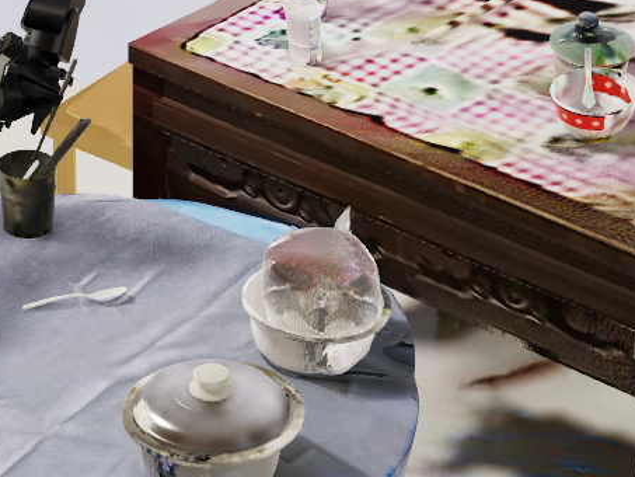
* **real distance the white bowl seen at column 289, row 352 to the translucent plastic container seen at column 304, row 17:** 0.57 meters
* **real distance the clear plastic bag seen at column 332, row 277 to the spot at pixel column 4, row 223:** 0.60 meters
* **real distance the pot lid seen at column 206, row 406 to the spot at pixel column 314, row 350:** 0.29 meters
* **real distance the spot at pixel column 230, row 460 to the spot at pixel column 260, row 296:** 0.45 meters
